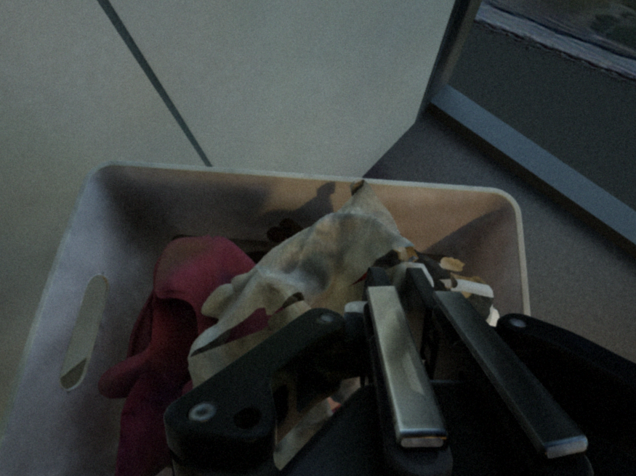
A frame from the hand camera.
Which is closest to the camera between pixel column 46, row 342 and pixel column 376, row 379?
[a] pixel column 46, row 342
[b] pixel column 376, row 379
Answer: b
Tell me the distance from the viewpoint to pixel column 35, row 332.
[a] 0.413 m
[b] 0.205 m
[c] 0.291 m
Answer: c
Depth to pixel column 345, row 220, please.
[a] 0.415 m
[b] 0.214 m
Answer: b
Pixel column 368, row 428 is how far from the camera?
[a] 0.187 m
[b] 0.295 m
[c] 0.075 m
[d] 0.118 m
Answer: c
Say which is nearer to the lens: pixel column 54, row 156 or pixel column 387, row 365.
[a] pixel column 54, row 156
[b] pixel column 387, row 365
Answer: b
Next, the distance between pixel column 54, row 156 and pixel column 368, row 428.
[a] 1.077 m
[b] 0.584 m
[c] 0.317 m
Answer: b
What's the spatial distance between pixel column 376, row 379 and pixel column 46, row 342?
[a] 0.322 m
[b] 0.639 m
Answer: a
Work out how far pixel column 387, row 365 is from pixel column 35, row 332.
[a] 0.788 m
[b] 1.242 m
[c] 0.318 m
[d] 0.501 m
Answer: c
